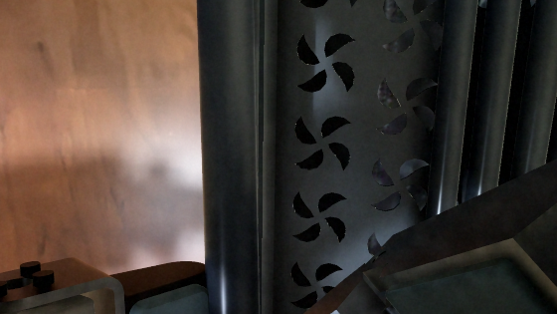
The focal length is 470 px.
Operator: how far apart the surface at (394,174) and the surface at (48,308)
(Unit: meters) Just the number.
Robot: 0.163
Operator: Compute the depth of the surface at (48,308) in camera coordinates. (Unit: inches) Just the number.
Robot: 3.4
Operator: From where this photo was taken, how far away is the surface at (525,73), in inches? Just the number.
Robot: 7.7
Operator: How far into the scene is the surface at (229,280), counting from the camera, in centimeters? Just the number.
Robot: 10.3
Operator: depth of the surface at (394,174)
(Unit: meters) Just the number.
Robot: 0.217
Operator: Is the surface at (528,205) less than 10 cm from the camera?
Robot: Yep
